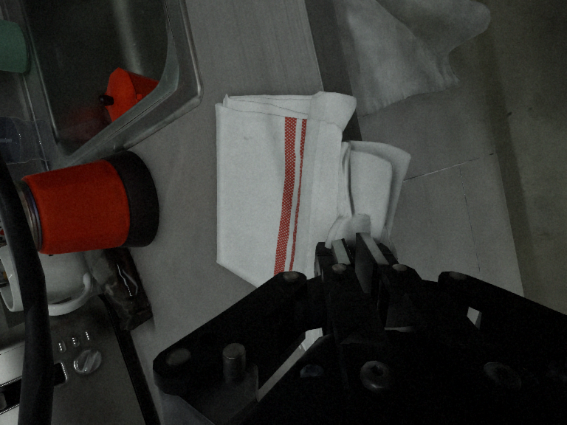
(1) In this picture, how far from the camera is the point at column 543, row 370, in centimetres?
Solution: Its depth is about 9.4 centimetres.
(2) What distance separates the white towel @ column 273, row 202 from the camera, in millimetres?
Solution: The depth is 251 millimetres.
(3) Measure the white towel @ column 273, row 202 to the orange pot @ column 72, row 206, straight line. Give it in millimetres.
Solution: It comes to 207 millimetres.
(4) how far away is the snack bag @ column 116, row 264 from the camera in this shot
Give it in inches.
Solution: 16.8 inches or so.
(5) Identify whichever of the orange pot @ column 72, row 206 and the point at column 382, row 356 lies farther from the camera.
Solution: The orange pot @ column 72, row 206 lies farther out.
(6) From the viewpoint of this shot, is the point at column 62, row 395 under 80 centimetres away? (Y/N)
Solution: Y
